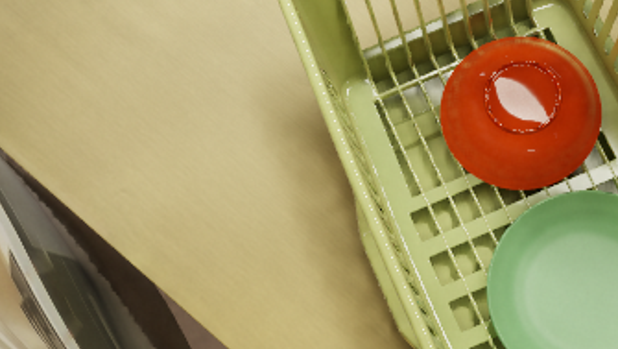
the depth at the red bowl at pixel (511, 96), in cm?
99.8

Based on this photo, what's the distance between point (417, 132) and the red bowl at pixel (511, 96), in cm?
9.9

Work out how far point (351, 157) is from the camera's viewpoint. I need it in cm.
90.9

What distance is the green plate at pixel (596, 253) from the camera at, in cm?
99.2

